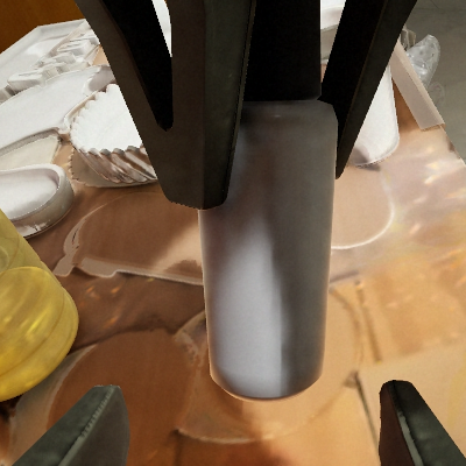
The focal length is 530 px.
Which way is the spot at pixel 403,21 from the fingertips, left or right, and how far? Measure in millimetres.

Right 30mm

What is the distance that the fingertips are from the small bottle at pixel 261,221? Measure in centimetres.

3.4cm

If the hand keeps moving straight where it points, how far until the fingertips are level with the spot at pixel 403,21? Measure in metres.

0.047m

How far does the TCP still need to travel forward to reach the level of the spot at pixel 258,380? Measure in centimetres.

0.8cm

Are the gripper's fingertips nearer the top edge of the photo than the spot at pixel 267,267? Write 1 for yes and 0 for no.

0

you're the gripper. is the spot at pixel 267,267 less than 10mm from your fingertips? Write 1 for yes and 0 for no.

0

